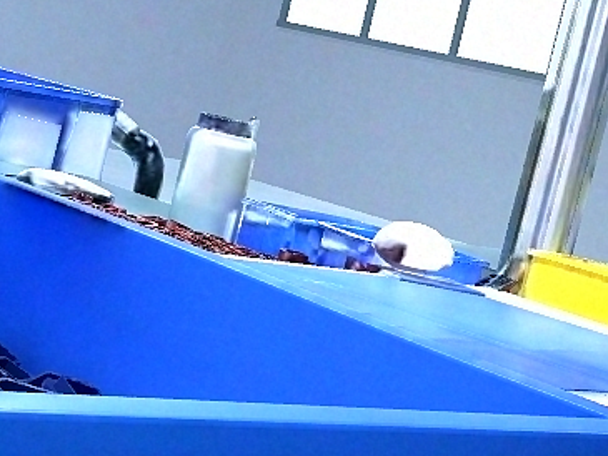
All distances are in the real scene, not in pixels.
Question: So how far is the spot at <22, 213> from the spot at <212, 313>?
Answer: 12.7 cm

Question: How much is the distance from the spot at <25, 327> to the spot at <583, 333>?
Answer: 87.8 cm

Question: Compute the depth of the spot at <593, 338> in camera coordinates.
Answer: 149.2 cm

